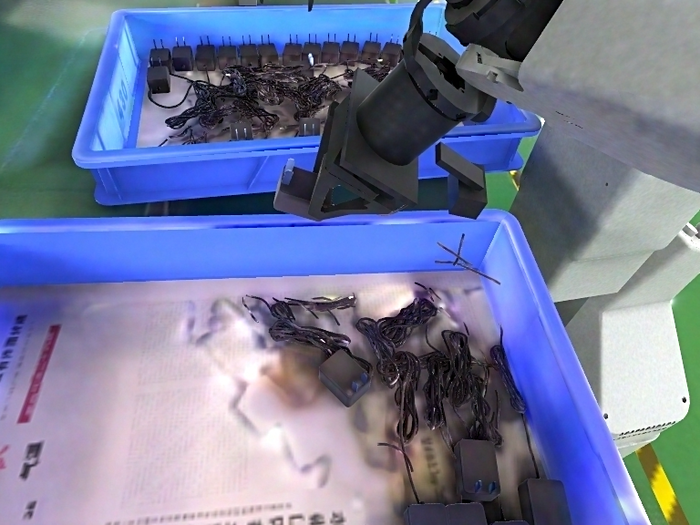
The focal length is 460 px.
Question: Would the spot at pixel (x=621, y=176) be more than 0.3m from the camera in this shot? Return a boolean.
Answer: true

Question: Please tell me the depth of the hank near (x=408, y=410) as seen from the camera. No need to be exact.
Answer: about 0.46m

Question: the depth at the adapter near (x=301, y=190)? No need to be exact.
Answer: about 0.39m

Question: Need depth of the spot at pixel (x=636, y=440) from the camera. No need to be exact.
Answer: about 0.99m

Question: Tell me the distance from the viewpoint to the spot at pixel (x=17, y=13). No need to be exact.
Answer: about 0.97m

Question: the depth at the spot at pixel (x=434, y=393)? No need to be exact.
Answer: about 0.47m

